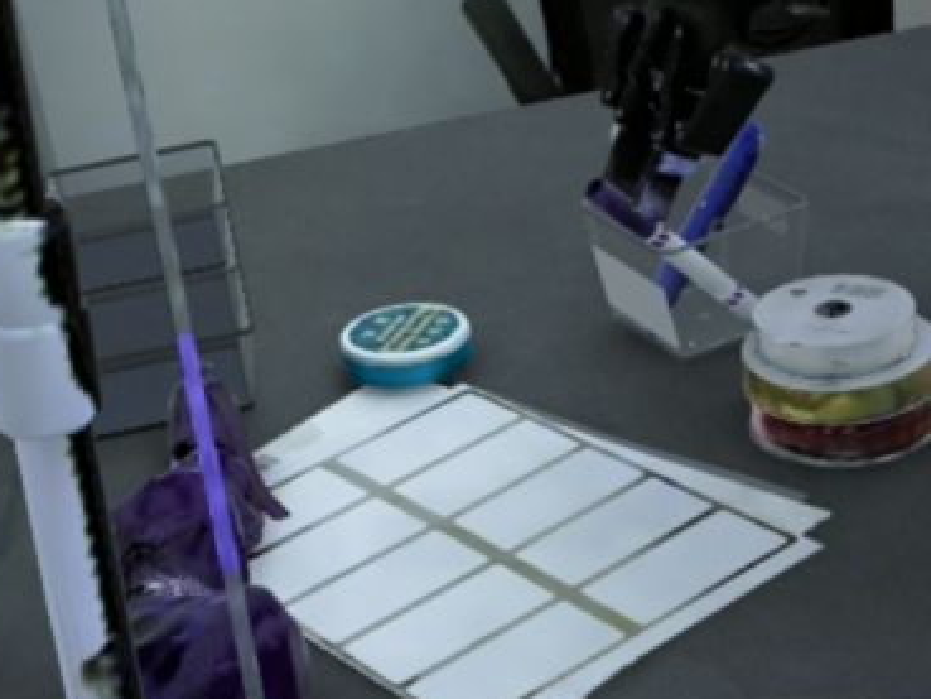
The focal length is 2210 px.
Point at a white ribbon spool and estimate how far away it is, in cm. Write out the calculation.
Position in the image: (838, 339)
Edge pixels: (757, 326), (913, 326)
Size in pixels = 913 − 757 = 156 px
True size ≈ 7.8 cm
Distance = focal length × true size / size in pixels = 2210 × 7.8 / 156 = 110.5 cm
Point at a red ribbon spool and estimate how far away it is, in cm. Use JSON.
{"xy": [859, 450], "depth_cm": 112.6}
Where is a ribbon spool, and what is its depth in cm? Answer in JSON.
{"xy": [803, 392], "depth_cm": 111.9}
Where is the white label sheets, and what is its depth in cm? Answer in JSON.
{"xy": [377, 558], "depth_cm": 112.3}
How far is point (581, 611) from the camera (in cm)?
104.8
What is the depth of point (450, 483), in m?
1.18
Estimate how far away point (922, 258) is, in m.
1.33
